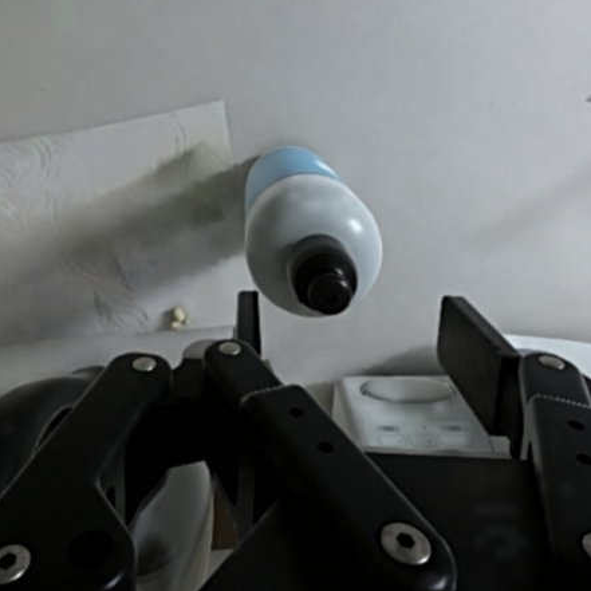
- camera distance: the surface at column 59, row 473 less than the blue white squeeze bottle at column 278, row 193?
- yes
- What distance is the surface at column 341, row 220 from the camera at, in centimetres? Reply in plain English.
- The estimated depth of the surface at column 341, row 220 from the camera is 22.6 centimetres.
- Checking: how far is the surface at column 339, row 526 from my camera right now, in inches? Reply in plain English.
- The distance from the camera to the surface at column 339, row 526 is 3.1 inches.
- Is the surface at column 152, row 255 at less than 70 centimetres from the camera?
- yes
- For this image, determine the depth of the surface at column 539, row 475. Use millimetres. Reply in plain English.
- Relative to the camera, the surface at column 539, row 475 sits at a depth of 96 millimetres.
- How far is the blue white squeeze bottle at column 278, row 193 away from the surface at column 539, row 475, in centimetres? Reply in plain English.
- The vector from the blue white squeeze bottle at column 278, row 193 to the surface at column 539, row 475 has a length of 16.5 centimetres.
